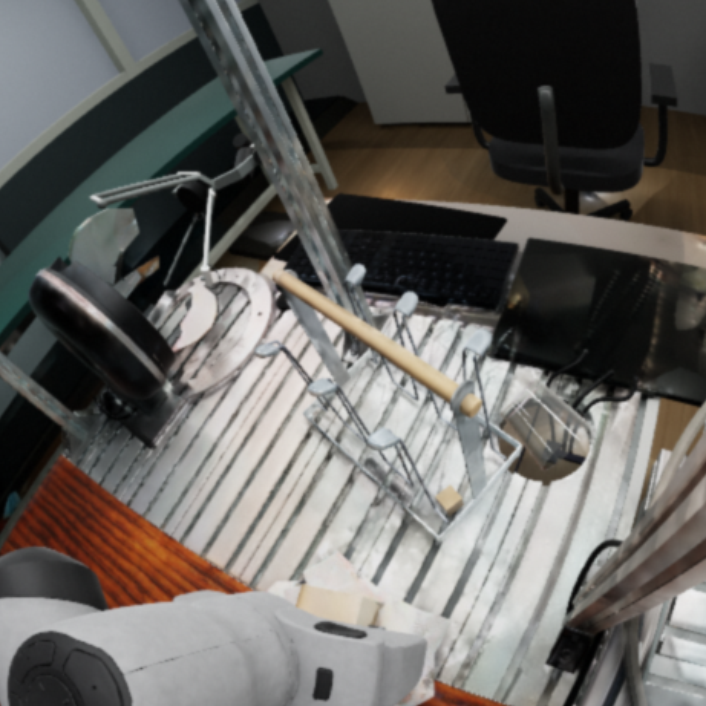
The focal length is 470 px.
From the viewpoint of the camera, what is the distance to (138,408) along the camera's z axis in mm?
665

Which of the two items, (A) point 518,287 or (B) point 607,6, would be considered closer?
(A) point 518,287

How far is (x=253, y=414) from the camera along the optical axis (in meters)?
0.616

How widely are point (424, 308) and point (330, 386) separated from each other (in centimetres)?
31.0

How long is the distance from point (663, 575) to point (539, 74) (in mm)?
1110

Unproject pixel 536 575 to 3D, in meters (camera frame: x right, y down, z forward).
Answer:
(0.175, 0.205, 0.387)

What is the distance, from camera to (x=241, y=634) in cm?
21.2

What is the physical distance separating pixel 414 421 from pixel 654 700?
1.256ft

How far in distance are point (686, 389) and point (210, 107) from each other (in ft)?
6.028

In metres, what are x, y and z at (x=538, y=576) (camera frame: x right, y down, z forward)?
(0.176, 0.206, 0.386)

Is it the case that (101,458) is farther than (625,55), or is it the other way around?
(625,55)

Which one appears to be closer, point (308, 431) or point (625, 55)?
point (308, 431)

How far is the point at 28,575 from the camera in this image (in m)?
0.211

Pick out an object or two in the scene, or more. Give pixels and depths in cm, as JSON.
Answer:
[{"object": "grey dish rack", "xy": [290, 288], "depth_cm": 42.9}, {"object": "laptop", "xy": [640, 300], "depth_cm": 51.7}]

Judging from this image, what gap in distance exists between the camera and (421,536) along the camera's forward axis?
448mm

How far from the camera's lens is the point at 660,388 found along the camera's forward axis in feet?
1.452

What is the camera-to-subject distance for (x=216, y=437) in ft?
2.003

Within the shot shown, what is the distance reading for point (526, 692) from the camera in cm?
32.1
